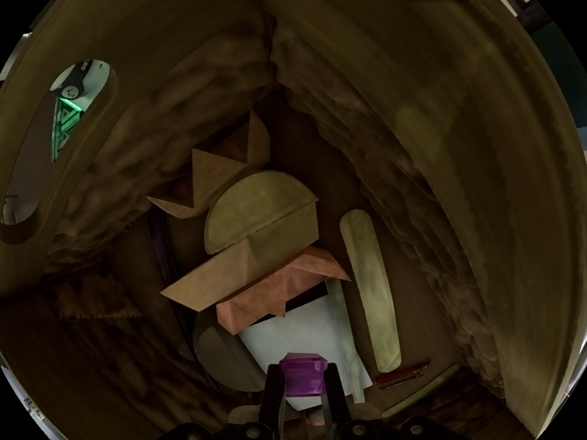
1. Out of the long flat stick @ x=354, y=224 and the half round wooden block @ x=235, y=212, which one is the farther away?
The long flat stick.
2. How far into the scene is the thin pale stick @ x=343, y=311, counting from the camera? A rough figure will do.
Around 12 cm.
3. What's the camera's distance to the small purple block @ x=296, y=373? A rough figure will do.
Around 8 cm.
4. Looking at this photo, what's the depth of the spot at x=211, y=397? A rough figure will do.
Around 13 cm.
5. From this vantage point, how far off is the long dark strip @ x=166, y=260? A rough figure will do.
Around 12 cm.
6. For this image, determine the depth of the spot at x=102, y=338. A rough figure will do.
Around 9 cm.
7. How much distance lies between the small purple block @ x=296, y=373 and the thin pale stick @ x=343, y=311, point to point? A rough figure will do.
Around 5 cm.
